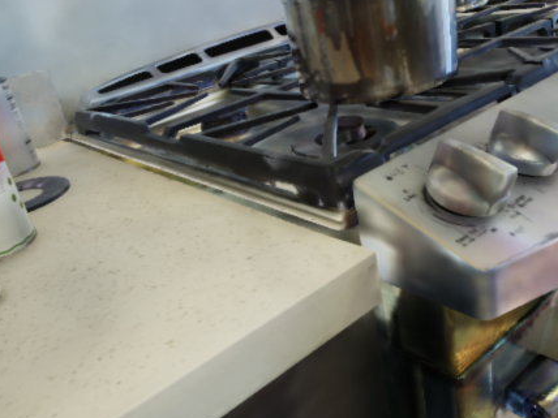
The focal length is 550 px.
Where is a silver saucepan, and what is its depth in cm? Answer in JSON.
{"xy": [402, 56], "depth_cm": 47.0}
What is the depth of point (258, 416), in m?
0.342
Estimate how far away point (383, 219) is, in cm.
35.4
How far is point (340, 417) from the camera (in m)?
0.395
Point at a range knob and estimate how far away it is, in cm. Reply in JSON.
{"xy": [516, 145], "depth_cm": 37.8}
